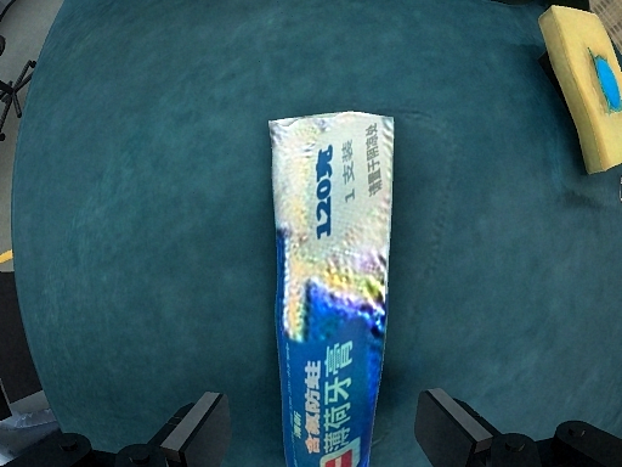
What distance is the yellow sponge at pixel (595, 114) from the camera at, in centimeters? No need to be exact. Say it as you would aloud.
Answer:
Nine centimetres
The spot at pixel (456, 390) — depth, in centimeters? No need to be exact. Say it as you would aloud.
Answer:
Eleven centimetres
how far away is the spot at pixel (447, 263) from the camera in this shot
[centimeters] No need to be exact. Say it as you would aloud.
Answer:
Twelve centimetres
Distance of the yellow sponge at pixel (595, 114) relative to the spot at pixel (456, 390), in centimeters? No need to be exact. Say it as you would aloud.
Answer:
Nineteen centimetres
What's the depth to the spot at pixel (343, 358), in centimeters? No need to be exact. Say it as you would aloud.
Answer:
Nine centimetres
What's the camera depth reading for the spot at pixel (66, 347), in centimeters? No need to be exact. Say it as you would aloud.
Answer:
Twelve centimetres
